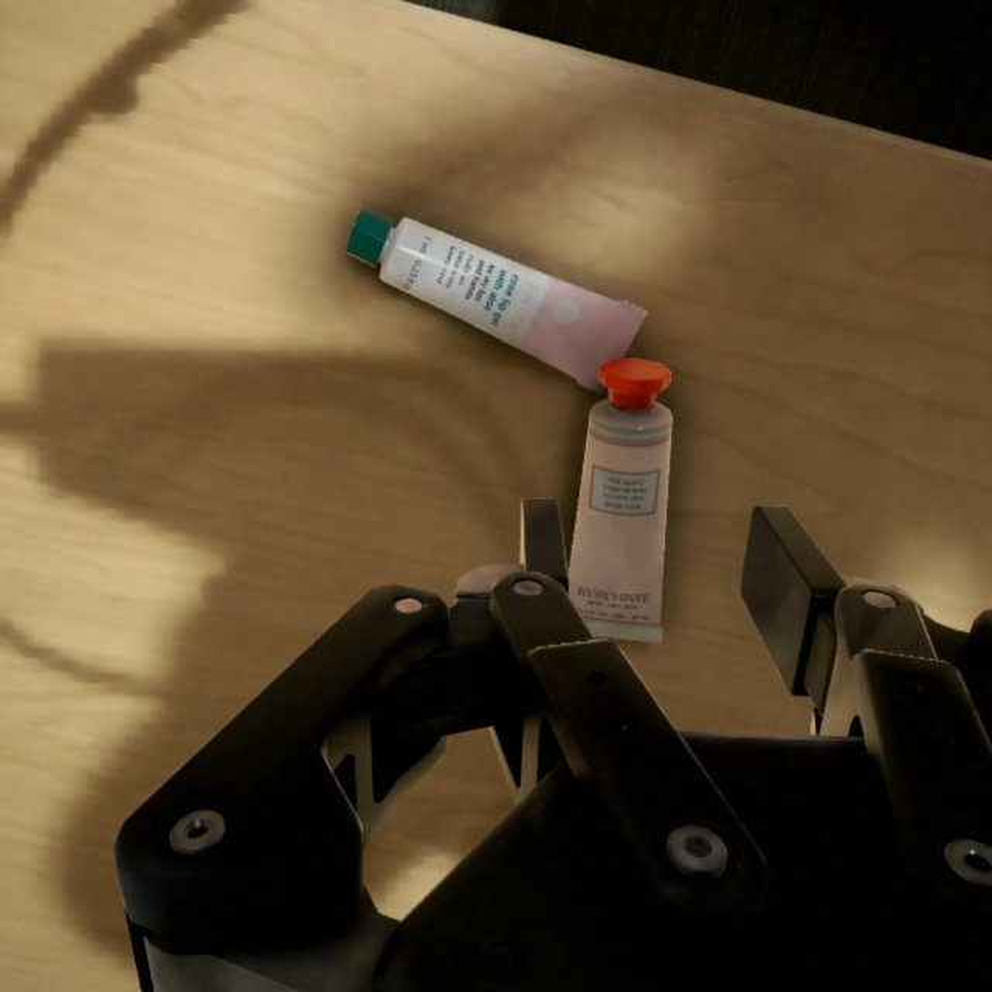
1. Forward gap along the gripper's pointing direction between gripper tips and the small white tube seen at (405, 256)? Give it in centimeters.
Roughly 3.1 centimeters.
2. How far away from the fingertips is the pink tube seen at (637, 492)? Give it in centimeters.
roughly 2.9 centimeters
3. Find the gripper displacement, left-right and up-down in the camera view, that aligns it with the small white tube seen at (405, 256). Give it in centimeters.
Go 5.4 centimeters left and 5.6 centimeters up.
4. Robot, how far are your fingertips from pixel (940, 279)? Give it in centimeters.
Distance is 10.1 centimeters.
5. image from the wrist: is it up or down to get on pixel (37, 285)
I'd say up.
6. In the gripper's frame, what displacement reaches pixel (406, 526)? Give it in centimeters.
It's 5.9 centimeters left, 1.8 centimeters down and 4.6 centimeters forward.
